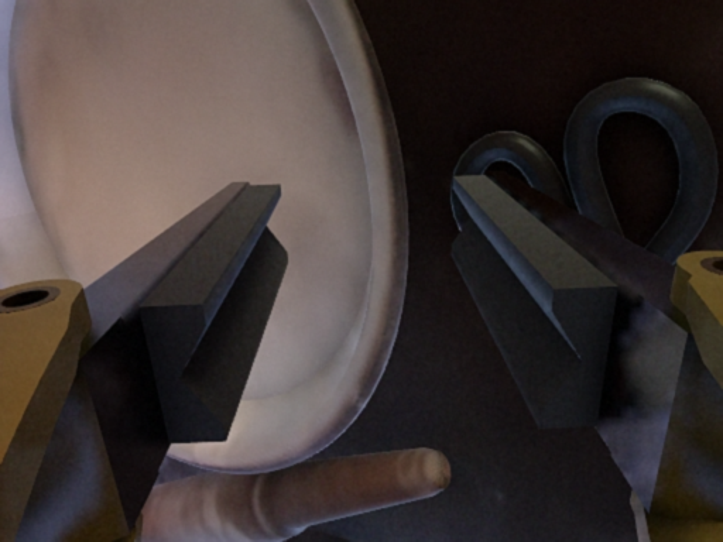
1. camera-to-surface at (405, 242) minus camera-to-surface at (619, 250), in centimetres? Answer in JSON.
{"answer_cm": 4.7}
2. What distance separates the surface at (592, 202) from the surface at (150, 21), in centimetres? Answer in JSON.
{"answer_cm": 14.1}
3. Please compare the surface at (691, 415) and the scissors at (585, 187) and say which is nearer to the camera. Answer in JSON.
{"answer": "surface at (691, 415)"}
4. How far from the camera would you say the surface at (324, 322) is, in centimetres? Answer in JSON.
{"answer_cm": 16.1}
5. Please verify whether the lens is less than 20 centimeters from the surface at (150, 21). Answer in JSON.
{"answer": true}
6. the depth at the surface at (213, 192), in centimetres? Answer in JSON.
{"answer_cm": 16.5}
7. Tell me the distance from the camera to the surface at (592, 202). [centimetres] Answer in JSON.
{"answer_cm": 14.8}
